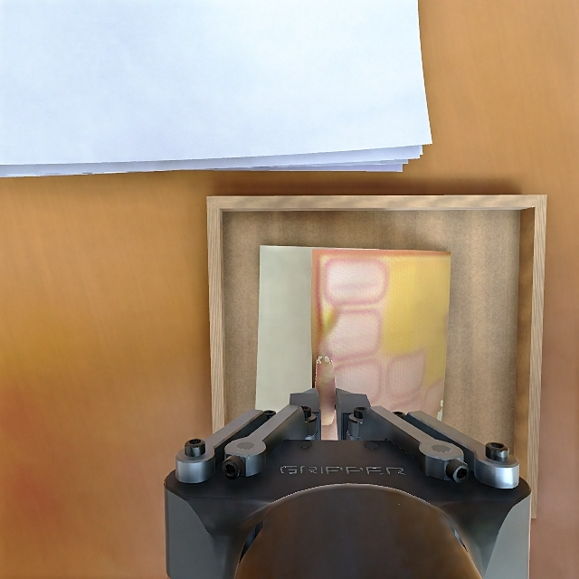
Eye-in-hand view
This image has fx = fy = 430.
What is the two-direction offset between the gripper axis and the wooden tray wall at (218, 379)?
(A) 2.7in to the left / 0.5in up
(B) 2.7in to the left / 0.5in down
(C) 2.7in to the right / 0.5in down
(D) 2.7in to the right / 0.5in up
(B) 2.7in to the left / 0.5in down
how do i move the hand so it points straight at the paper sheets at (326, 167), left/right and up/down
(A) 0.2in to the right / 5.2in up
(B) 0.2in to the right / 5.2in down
(A) 0.2in to the right / 5.2in up
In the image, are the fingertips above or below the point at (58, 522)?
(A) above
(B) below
(A) above
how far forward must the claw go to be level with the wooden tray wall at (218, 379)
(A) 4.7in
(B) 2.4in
(B) 2.4in
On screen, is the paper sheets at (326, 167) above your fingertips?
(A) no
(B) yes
(B) yes
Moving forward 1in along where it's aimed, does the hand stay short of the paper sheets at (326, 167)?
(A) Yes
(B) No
(A) Yes
